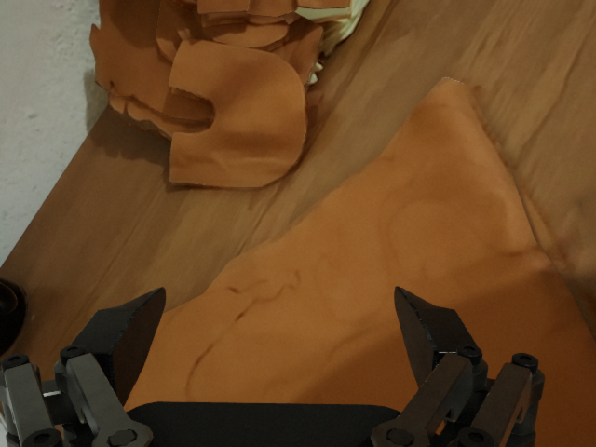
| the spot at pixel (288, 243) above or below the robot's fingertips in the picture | above |
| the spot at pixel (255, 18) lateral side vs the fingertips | left |
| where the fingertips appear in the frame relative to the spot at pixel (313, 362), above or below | above |
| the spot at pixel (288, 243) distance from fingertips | 12 centimeters |
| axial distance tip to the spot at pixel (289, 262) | 11 centimeters |
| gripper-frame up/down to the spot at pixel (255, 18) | 11 centimeters up |
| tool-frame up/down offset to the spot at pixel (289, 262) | 3 centimeters down |
